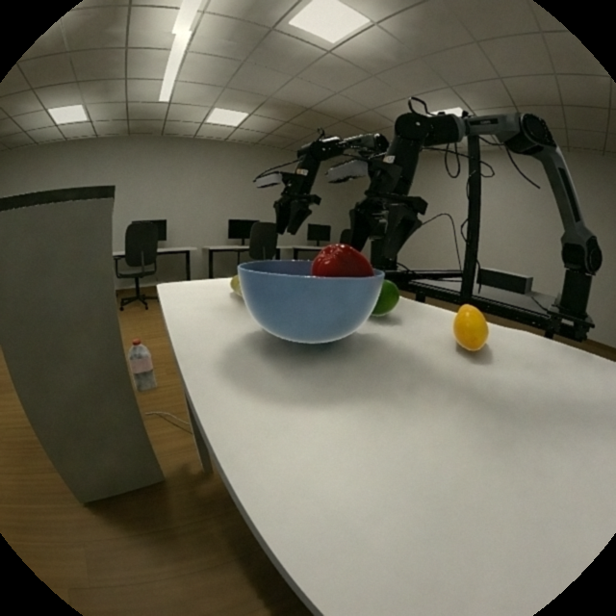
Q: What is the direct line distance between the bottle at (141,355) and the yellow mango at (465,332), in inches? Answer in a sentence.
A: That's roughly 60.9 in.
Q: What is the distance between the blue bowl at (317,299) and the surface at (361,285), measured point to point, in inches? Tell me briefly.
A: Just about 2.0 in.
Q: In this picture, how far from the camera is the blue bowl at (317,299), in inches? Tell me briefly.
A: Looks like 10.6 in.
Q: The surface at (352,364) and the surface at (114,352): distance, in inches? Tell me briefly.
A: Straight line: 27.2 in.
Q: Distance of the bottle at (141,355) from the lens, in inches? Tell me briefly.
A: Maybe 50.9 in.
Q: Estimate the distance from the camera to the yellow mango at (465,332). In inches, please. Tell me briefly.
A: 12.4 in or so.
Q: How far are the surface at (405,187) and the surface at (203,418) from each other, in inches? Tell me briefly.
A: Roughly 15.8 in in a straight line.
